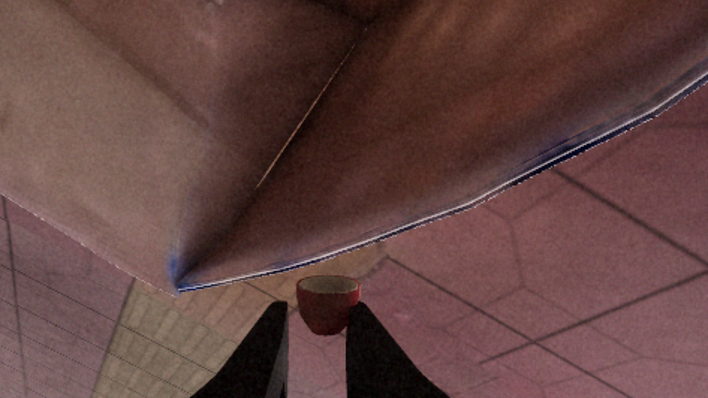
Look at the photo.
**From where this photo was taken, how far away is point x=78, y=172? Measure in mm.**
401mm

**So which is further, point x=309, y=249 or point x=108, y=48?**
Point x=108, y=48

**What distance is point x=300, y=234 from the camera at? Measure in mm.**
366mm

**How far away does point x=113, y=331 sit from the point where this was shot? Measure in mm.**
1621mm

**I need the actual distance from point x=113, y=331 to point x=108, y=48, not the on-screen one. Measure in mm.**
1387mm

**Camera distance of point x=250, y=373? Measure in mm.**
79mm

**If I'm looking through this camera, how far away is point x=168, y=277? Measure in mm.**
422mm

